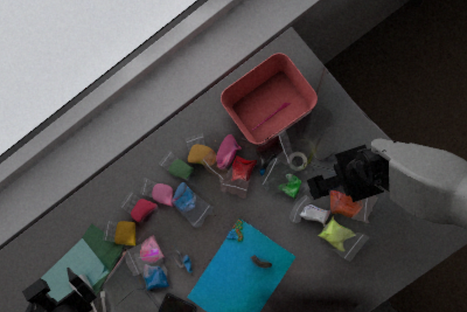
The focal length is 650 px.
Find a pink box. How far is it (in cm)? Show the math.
Position in the image: (280, 89)
Edge pixels: (235, 123), (302, 75)
Size in the image = sqrt((302 - 235)^2 + (123 - 75)^2) = 82 px
Actual size ≈ 17.0 cm
Depth = focal length * actual size / size in the image = 650 * 17.0 / 82 = 134.8 cm
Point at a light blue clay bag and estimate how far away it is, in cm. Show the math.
Position in the image: (197, 207)
Edge pixels: (175, 193), (205, 218)
Size in the image = sqrt((205 - 175)^2 + (218 - 193)^2) = 39 px
Actual size ≈ 8.8 cm
Depth = focal length * actual size / size in the image = 650 * 8.8 / 39 = 146.7 cm
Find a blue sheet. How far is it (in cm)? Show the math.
Position in the image: (246, 290)
Edge pixels: (212, 258), (269, 296)
Size in the image = sqrt((269 - 212)^2 + (296 - 258)^2) = 69 px
Actual size ≈ 14.8 cm
Depth = focal length * actual size / size in the image = 650 * 14.8 / 69 = 139.4 cm
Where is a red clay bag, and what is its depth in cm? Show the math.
Position in the image: (234, 181)
Edge pixels: (232, 193), (243, 159)
Size in the image = sqrt((243 - 232)^2 + (193 - 159)^2) = 36 px
Actual size ≈ 8.2 cm
Depth = focal length * actual size / size in the image = 650 * 8.2 / 36 = 148.1 cm
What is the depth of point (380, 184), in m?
1.149
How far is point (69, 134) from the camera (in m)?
1.569
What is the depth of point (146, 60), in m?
1.509
